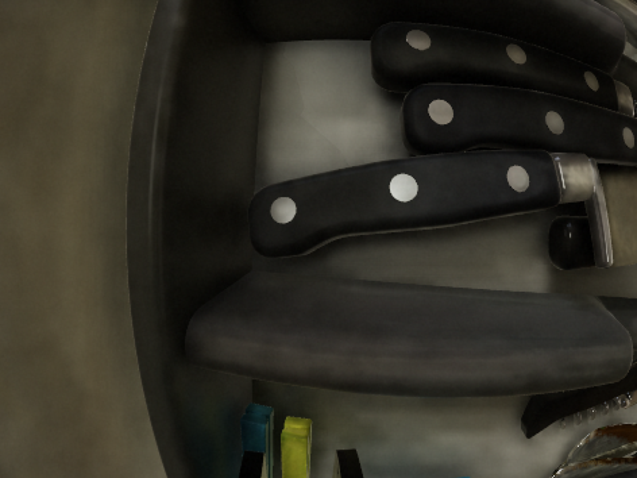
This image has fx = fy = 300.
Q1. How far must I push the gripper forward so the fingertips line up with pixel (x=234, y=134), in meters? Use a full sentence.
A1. The forward offset of pixel (x=234, y=134) from the gripper's fingertips along the gripper's axis is 0.01 meters.

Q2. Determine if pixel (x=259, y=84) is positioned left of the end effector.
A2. yes

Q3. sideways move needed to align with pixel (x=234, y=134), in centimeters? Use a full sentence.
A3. The left-right offset of pixel (x=234, y=134) with respect to the end effector is 2 centimeters left.

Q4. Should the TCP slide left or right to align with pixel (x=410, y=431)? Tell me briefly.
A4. Relative to my fingers, pixel (x=410, y=431) is on my right.

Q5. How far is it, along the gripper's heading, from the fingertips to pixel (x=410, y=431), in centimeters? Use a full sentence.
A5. Moving straight along its axis, the tool tip reaches the level of pixel (x=410, y=431) after 1 centimeter.

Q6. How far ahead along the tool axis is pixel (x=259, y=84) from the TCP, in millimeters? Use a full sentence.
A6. For the fingertips to be even with pixel (x=259, y=84), the arm must advance 24 millimeters.

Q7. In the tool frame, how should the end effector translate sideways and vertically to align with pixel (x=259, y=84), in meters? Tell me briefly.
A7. Move the gripper 0.01 meters left and 0.13 meters up.

